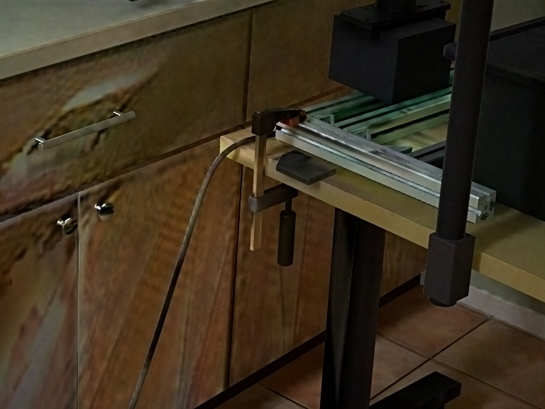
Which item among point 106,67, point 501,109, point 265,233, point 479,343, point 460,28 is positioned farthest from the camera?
point 479,343

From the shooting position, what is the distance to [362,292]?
91.80 inches

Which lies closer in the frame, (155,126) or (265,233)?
(155,126)

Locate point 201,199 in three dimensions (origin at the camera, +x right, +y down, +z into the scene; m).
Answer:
(-0.107, -0.007, 2.004)

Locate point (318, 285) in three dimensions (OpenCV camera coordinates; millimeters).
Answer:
(94, 168, 2726)

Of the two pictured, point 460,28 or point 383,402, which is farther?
point 383,402

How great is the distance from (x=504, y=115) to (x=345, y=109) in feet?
1.06

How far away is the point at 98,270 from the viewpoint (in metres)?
2.16

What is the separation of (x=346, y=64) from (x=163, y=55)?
0.30 meters

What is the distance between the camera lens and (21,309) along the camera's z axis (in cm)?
204.8

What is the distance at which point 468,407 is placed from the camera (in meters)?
2.80

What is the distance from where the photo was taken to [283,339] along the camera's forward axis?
105.80 inches

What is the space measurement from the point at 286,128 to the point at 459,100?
1.487 ft

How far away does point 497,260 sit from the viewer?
5.587 feet

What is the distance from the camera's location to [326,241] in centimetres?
269.2

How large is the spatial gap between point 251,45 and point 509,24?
841 mm

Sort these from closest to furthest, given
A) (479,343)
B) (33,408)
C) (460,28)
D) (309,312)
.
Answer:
(460,28) → (33,408) → (309,312) → (479,343)

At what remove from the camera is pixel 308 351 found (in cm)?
295.3

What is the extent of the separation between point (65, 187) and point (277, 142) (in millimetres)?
333

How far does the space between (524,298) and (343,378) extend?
33.76 inches

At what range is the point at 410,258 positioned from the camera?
300.6 cm

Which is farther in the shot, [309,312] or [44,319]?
[309,312]

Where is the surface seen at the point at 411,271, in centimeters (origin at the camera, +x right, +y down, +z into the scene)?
(32.0, 15.4, 303.3)
